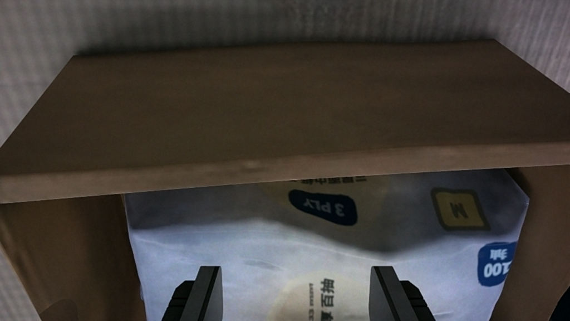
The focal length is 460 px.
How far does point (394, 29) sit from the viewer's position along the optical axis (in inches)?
10.44

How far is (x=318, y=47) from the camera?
0.256 metres

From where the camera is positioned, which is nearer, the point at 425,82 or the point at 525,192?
the point at 425,82

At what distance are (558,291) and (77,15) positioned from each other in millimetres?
291

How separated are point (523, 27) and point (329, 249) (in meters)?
0.180

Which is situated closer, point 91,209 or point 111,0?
point 111,0

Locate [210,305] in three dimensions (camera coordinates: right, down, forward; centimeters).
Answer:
(-2.3, 4.4, 13.8)

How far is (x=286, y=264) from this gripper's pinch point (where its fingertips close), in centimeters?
6.7

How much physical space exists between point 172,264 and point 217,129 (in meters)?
0.082

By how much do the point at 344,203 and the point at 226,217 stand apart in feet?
0.206

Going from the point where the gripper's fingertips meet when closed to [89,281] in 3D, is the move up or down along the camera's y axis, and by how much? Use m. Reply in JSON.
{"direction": "down", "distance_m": 0.022}

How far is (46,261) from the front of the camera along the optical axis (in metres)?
0.211

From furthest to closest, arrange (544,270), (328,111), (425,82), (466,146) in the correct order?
(544,270) > (425,82) > (328,111) > (466,146)

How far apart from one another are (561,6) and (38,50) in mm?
301

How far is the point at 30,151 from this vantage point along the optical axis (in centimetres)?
17.5

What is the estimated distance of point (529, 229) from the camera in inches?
10.03

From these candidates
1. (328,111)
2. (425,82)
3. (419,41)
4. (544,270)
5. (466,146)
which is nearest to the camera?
(466,146)

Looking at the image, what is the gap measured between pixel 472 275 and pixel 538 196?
58 mm

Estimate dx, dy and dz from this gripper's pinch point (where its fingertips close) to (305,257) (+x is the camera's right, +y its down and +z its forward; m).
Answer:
(0.006, 0.001, 0.064)

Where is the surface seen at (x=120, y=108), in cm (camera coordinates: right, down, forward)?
(-7.3, -2.3, 20.2)

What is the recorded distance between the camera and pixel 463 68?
0.237 meters

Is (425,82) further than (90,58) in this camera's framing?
No

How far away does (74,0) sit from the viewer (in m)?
0.240

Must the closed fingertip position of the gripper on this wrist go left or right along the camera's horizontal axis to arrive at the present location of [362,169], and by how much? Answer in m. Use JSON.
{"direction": "right", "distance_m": 0.025}

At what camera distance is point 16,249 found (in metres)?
0.187

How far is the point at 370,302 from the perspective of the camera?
162mm

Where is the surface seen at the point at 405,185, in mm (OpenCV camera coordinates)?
(66, 14, 247)
